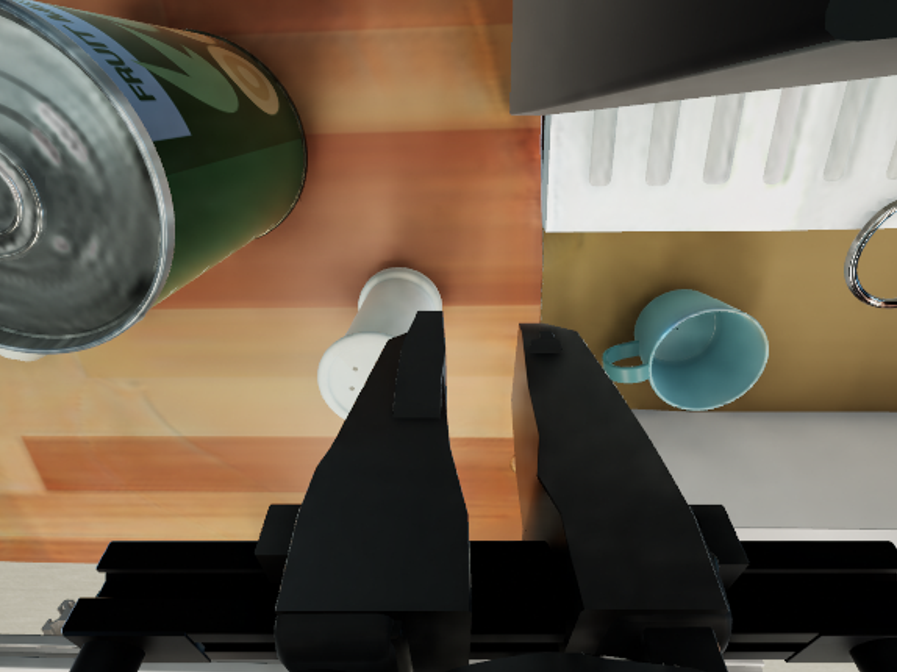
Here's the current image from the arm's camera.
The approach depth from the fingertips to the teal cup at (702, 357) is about 134 millimetres.
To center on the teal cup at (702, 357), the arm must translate right.
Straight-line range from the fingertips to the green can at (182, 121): 73 millimetres.
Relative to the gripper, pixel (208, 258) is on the left.
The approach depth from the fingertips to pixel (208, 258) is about 27 millimetres.
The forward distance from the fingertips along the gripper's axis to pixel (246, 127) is 51 millimetres.
